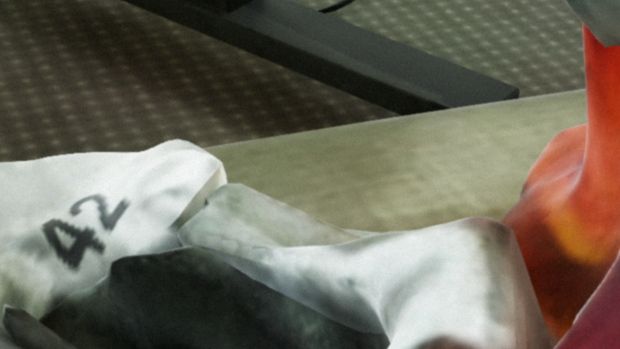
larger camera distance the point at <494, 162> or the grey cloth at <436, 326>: point at <494, 162>
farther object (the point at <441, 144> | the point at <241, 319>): point at <441, 144>
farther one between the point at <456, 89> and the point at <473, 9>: point at <473, 9>
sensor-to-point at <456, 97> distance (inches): 48.0
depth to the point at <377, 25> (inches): 59.0
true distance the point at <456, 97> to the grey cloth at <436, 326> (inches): 40.7
